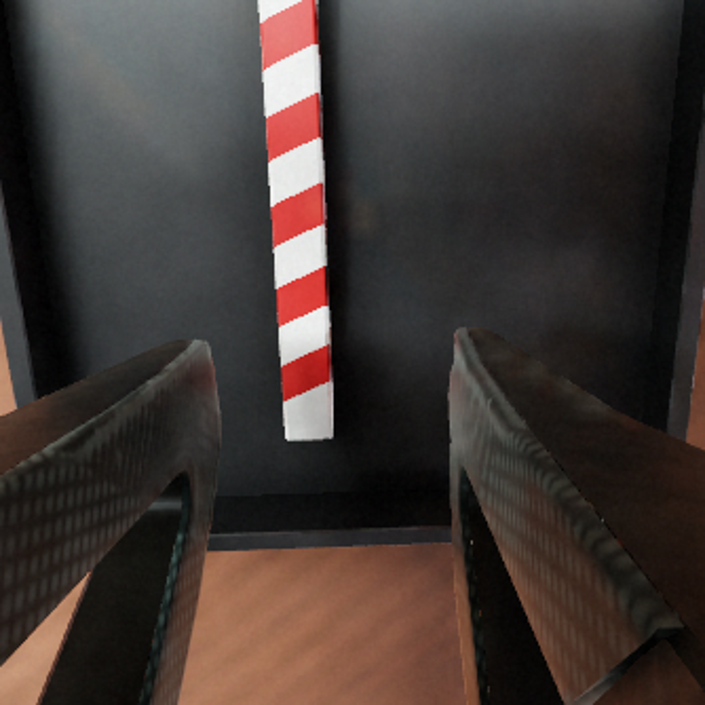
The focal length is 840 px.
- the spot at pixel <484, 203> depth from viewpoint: 11.2 cm
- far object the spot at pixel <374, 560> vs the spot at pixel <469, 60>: The spot at pixel <374, 560>
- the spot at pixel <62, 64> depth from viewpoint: 10.4 cm
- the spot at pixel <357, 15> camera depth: 10.2 cm
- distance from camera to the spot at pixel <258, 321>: 11.9 cm
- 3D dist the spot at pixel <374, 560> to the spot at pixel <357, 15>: 8.4 cm
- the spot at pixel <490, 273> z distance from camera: 11.6 cm
